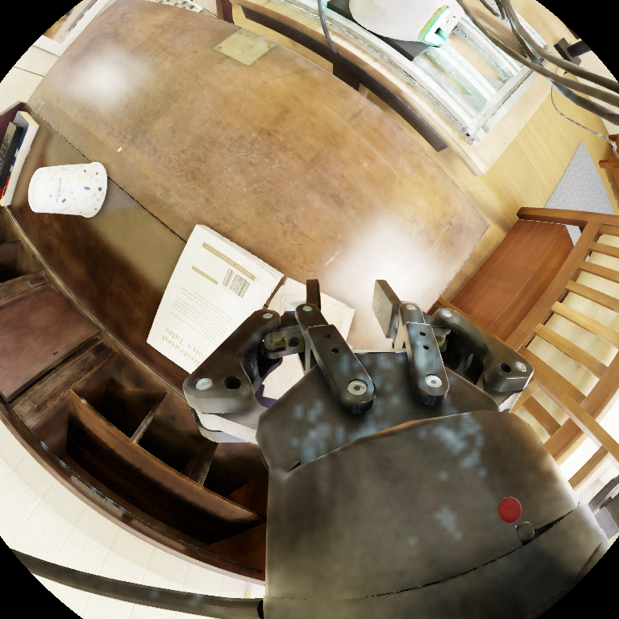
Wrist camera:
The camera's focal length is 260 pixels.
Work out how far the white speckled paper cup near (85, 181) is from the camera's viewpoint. The depth is 9.7 inches.
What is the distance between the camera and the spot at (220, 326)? About 13.1 inches from the camera.
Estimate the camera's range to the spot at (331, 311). Maybe 13.9 inches.
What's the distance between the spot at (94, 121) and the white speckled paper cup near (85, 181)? ~5.7 inches
